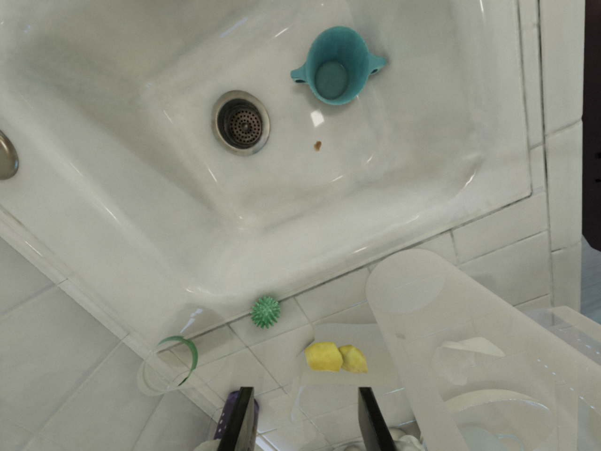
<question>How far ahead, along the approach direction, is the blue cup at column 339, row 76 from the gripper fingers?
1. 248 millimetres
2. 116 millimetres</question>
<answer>1</answer>
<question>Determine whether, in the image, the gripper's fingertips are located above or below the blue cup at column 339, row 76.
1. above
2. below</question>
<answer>2</answer>
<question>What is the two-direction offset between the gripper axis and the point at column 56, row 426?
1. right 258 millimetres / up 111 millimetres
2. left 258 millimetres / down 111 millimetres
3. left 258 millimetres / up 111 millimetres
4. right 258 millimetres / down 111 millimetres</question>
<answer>2</answer>
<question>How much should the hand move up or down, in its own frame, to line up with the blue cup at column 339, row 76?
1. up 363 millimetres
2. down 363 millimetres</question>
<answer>1</answer>
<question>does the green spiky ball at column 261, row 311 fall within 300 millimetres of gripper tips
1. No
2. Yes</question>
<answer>2</answer>
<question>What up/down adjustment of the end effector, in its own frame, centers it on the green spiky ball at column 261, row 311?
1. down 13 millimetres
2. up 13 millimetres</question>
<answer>1</answer>
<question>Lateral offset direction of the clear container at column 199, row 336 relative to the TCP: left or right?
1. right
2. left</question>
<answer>2</answer>
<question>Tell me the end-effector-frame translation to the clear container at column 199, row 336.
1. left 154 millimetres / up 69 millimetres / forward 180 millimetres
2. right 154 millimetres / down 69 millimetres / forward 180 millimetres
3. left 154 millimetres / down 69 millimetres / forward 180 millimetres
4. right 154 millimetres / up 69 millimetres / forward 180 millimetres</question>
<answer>3</answer>
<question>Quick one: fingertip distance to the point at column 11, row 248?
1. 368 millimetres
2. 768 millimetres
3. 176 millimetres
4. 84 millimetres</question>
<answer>1</answer>
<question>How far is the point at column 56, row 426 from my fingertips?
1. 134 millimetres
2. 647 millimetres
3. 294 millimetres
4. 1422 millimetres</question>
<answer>3</answer>
